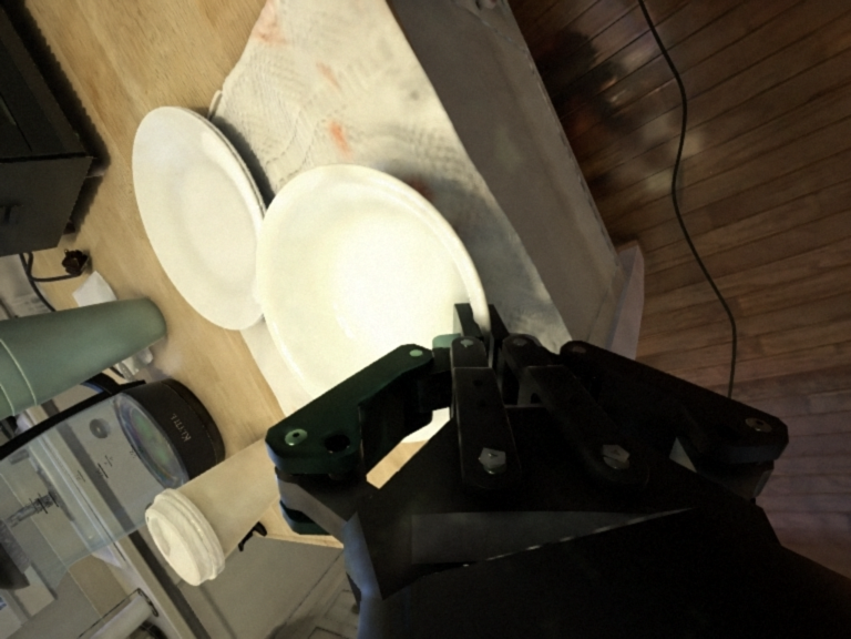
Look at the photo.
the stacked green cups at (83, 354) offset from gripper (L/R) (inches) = left: 14.2
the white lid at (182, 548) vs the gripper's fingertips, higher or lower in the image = lower
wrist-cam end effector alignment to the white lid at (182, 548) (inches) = left: 8.9; down: 9.2
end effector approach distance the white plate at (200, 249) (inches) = 7.1
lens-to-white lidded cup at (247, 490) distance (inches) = 13.9
